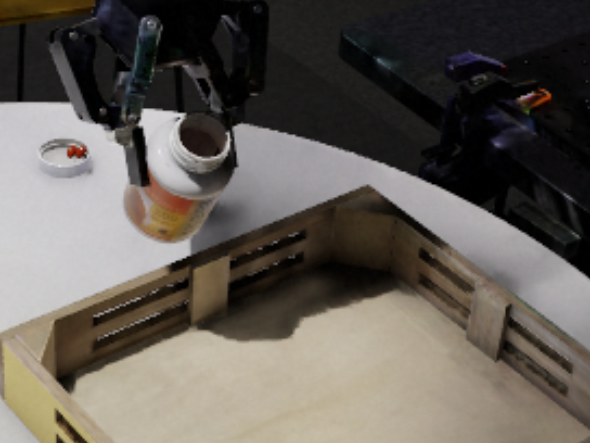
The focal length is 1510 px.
Prompt: teleop here, will the white bottle @ [172, 166] fit between the pads at 12 cm open? Answer yes or no.
Response: yes

Prompt: How far does the camera sit from the white bottle lid @ [50, 148]? Reply in plain English.
Response: Depth: 116.7 cm.

